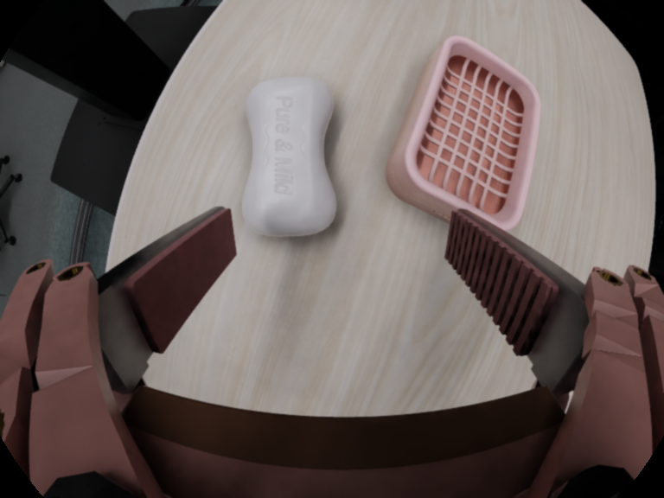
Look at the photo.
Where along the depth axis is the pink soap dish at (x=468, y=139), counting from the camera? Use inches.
6.0 in

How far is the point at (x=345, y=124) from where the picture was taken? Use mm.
151 mm

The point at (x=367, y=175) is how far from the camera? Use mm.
154 mm

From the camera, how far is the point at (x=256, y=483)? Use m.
0.013 m

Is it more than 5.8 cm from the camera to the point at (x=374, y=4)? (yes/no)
yes

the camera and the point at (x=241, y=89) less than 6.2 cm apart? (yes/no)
no

